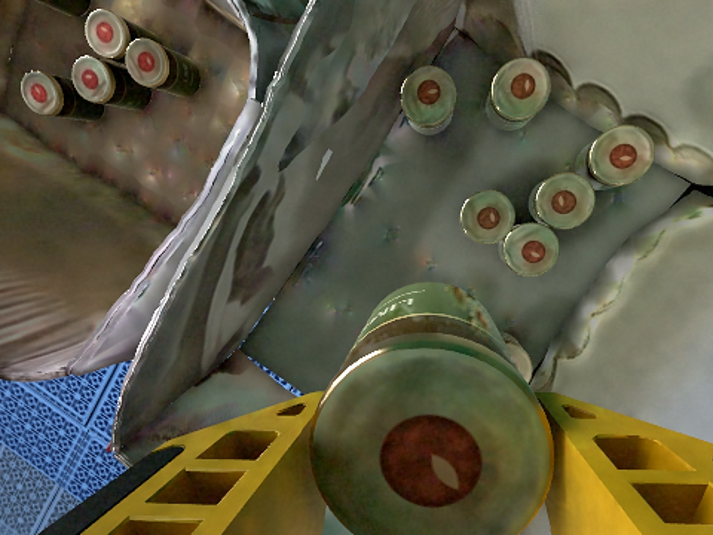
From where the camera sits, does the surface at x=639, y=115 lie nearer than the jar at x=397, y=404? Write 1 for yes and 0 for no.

0

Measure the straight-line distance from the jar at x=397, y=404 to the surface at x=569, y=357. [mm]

~333 mm

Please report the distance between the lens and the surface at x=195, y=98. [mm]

~497 mm

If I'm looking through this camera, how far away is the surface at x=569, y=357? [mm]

~328 mm

